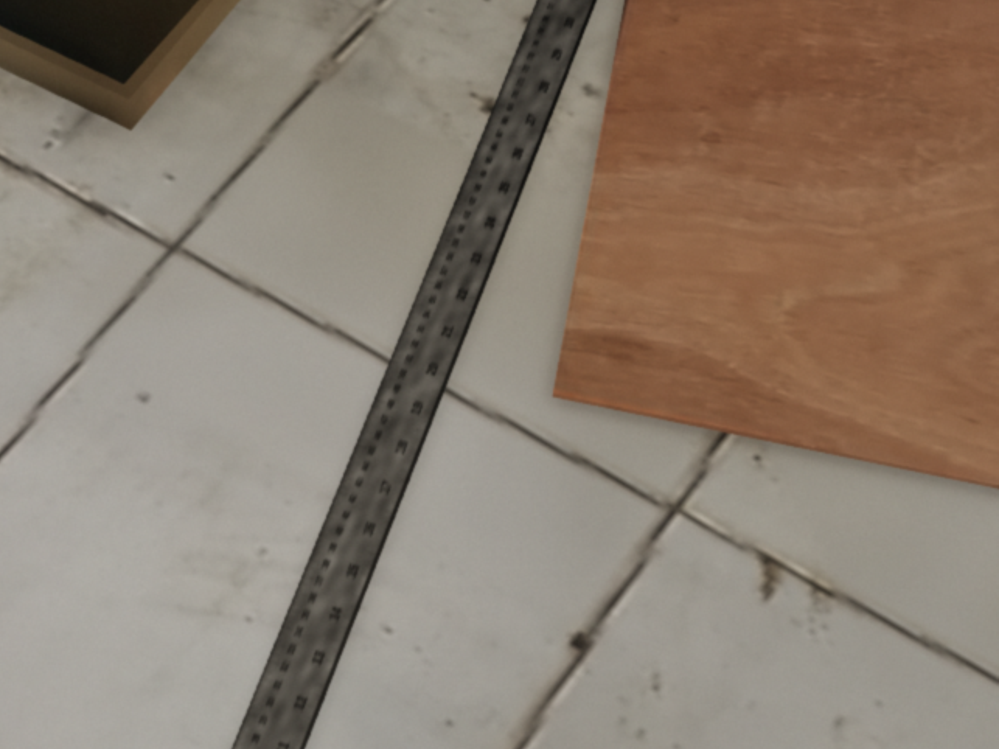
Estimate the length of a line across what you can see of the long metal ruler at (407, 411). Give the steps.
Real size ≈ 3.2 cm
Edge pixels: (374, 398), (431, 421)
Size in pixels = √((431 - 374)² + (421 - 398)²) = 61 px
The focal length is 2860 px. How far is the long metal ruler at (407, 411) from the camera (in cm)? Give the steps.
Distance from the camera = focal length × real size / size in pixels = 2860 × 3.2 / 61 = 150.0 cm
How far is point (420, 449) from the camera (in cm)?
144.9
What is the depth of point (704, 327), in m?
1.49
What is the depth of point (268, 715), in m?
1.35
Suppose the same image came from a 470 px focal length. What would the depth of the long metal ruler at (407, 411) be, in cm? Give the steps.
Distance from the camera = focal length × real size / size in pixels = 470 × 3.2 / 61 = 24.7 cm
